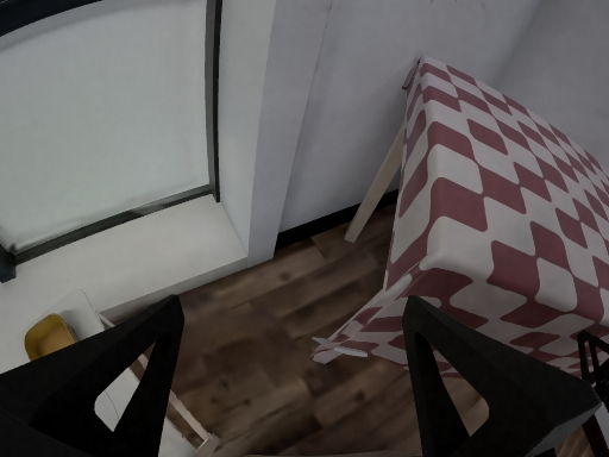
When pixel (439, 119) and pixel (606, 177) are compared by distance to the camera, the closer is pixel (439, 119).
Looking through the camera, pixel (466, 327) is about eight centimetres away.
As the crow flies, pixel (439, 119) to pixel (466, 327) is forty-five centimetres.
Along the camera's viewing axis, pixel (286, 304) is one hundred three centimetres out.
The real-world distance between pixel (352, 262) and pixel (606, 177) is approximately ninety-nine centimetres.
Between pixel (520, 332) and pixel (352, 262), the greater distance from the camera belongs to pixel (352, 262).
